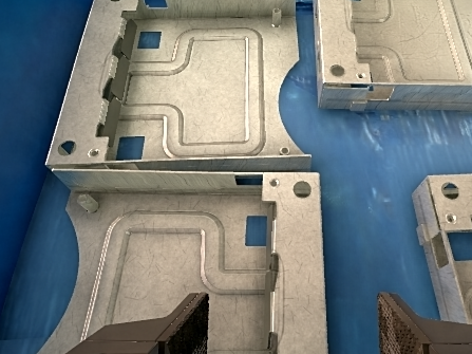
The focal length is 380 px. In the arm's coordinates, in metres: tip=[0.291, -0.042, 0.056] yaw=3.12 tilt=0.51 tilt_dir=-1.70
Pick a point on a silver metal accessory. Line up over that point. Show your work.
Silver metal accessory: at (411, 49)
Going straight down, the gripper lands at: (287, 342)
Error right in the picture ~ 0.076 m
Error up in the picture ~ 0.160 m
Picture right, in the arm's axes = (cos(yaw), sin(yaw)) = (cos(3.12), sin(3.12)) = (-1.000, 0.022)
Picture up, in the arm's axes = (-sin(yaw), cos(yaw)) = (-0.022, -1.000)
Move = error right * picture right + error up * picture up = 0.076 * (-1.000, 0.022) + 0.160 * (-0.022, -1.000) = (-0.080, -0.158) m
New position = tip + move = (0.291, -0.042) + (-0.080, -0.158) = (0.211, -0.200) m
Length of the move = sqrt((-0.080)**2 + (-0.158)**2) = 0.177 m
Already lined up (within 0.02 m)? 0.177 >= 0.02, so no
